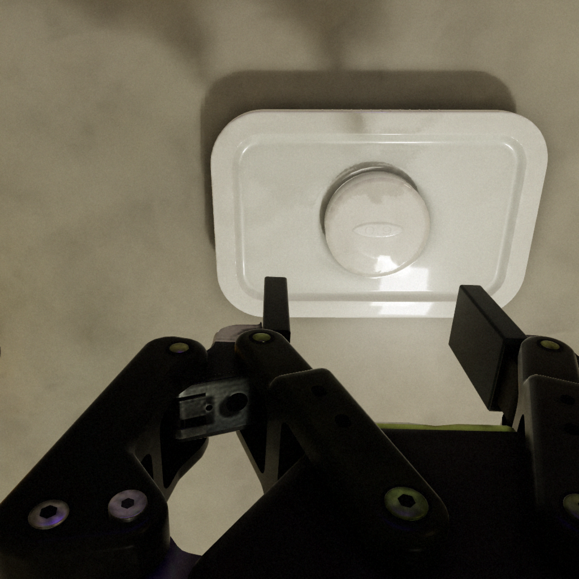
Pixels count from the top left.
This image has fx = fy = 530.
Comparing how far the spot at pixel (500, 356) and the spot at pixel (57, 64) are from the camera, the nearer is the spot at pixel (500, 356).
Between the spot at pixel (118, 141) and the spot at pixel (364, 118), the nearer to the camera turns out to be the spot at pixel (364, 118).
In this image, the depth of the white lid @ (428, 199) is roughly 258 mm.
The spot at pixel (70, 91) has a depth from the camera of 267 mm.
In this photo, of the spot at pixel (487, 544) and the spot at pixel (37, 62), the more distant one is the spot at pixel (37, 62).
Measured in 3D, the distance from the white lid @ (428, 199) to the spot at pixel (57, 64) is 194 mm.
